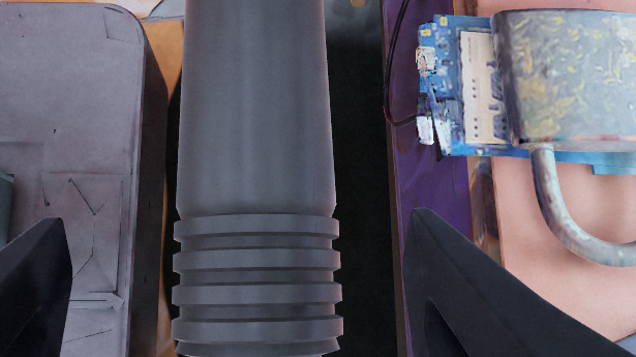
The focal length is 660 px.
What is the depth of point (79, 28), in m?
0.703
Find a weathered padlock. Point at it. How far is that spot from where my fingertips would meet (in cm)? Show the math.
Where the fingertips would meet: at (236, 241), depth ≈ 11.2 cm
Weathered padlock: at (599, 78), depth ≈ 19.1 cm
Forward = object depth − fingertip depth = 19.1 − 11.2 = 7.9 cm
Right of the fingertips ≈ 10.1 cm
Down from the fingertips ≈ -3.1 cm
Total distance = √(forward² + right² + down²) = √(7.9² + 10.1² + (-3.1)²) = 13.2 cm
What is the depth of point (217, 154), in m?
0.120
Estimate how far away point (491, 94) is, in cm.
20.7
